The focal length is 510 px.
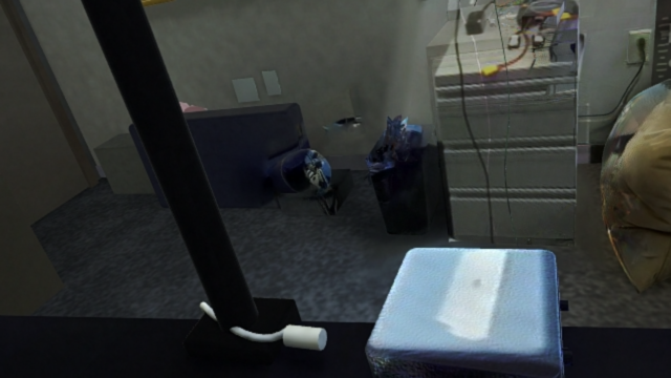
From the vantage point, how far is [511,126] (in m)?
1.472

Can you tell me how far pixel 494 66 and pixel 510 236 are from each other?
0.570m

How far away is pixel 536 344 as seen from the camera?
0.298 m

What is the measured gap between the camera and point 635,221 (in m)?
1.347

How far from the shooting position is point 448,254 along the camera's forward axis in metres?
0.393

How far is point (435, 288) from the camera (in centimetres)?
36.1

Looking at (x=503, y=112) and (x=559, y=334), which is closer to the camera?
(x=559, y=334)

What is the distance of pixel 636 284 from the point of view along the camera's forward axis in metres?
1.355

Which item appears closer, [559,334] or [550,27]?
[559,334]

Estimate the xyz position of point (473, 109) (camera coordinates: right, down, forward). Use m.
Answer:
(0.412, -0.236, 1.510)

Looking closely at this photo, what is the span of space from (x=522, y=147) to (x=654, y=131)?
332mm

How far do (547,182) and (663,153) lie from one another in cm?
30.9

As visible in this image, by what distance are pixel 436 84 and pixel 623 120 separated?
593 mm

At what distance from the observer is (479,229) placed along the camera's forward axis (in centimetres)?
168.4

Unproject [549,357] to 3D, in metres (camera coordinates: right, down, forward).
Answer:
(0.122, 0.096, 0.288)

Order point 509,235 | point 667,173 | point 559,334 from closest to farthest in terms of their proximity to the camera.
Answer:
point 559,334 < point 667,173 < point 509,235

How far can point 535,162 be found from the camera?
1.498 metres

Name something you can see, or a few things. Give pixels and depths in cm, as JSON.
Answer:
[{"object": "filing cabinet drawer", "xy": [478, 78], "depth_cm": 143.7}]
